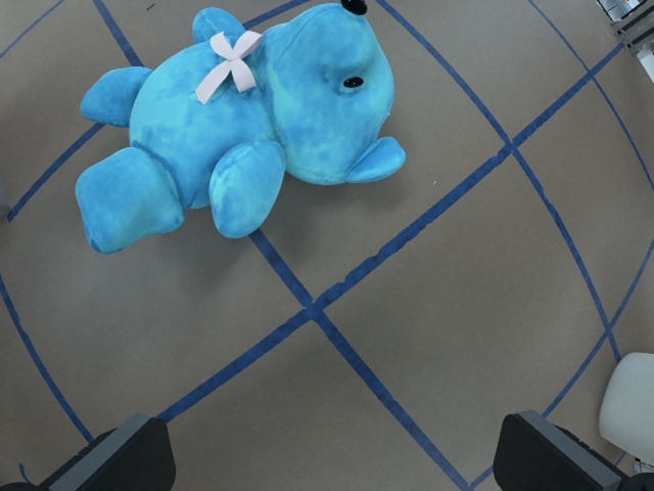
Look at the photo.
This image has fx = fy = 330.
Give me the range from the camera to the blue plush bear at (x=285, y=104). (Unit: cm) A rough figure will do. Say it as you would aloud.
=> Sixteen centimetres.
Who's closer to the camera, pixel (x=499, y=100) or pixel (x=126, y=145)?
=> Pixel (x=126, y=145).
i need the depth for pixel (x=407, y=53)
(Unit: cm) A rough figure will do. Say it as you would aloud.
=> Twenty-seven centimetres.
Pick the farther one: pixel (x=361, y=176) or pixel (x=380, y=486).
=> Pixel (x=380, y=486).
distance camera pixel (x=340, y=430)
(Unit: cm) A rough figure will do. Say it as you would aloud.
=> Twenty-three centimetres.
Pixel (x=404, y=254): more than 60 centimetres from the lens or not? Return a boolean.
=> False
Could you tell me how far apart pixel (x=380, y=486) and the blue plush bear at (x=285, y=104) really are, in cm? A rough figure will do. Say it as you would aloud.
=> Thirty centimetres.
